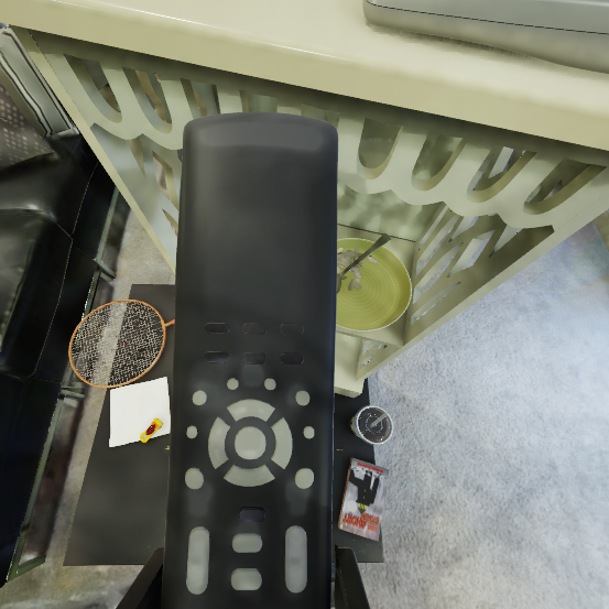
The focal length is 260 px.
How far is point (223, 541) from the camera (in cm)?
8.1
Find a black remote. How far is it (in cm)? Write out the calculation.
Location: (234, 450)
Opposite edges: (169, 437), (333, 441)
Apparent size = √((333 − 169)² + (441 − 437)²) = 164 px
Actual size ≈ 5.4 cm
Distance = focal length × actual size ÷ apparent size = 260 × 5.4 ÷ 164 = 8.6 cm
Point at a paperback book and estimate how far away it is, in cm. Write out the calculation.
Location: (356, 508)
Opposite edges: (343, 495), (384, 503)
Apparent size = √((384 − 343)² + (503 − 495)²) = 42 px
Actual size ≈ 10.9 cm
Distance = focal length × actual size ÷ apparent size = 260 × 10.9 ÷ 42 = 67.5 cm
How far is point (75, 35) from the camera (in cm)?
13.7
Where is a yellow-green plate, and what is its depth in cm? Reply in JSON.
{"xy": [380, 292], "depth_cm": 46.9}
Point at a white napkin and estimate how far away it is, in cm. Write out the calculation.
Location: (147, 400)
Opposite edges: (131, 384), (142, 432)
Apparent size = √((142 − 131)² + (432 − 384)²) = 49 px
Actual size ≈ 14.9 cm
Distance = focal length × actual size ÷ apparent size = 260 × 14.9 ÷ 49 = 79.1 cm
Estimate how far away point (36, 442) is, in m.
0.924
